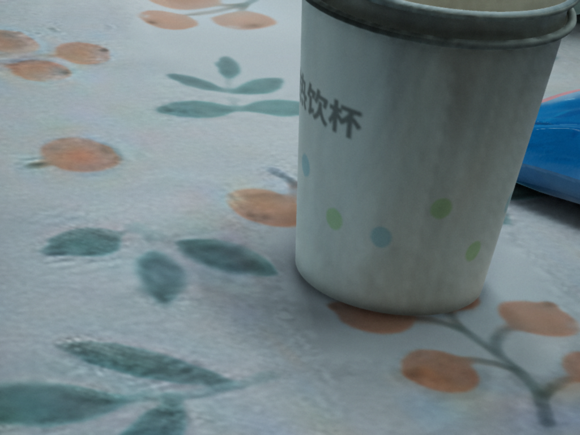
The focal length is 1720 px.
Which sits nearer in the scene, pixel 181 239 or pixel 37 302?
pixel 37 302

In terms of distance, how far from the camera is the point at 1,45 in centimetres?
58.7

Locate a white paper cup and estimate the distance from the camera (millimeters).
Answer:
(416, 197), 428 millimeters

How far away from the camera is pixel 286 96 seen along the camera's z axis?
578mm

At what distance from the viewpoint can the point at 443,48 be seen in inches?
16.00

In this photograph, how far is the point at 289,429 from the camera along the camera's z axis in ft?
1.270

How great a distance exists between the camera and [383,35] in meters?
0.406

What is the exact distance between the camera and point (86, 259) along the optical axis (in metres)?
0.451

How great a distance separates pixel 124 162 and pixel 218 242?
2.14 inches

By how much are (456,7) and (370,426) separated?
133mm

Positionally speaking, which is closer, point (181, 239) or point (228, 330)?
point (228, 330)

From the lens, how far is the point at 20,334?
40.9 centimetres

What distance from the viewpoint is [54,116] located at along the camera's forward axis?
53.6 cm

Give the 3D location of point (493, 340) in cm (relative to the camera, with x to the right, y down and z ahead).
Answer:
(5.2, 3.2, 43.9)

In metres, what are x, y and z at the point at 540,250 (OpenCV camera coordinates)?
(0.072, 0.010, 0.494)

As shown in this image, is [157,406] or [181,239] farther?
[181,239]

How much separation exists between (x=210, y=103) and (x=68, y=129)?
0.056m

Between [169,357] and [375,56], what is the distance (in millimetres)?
87
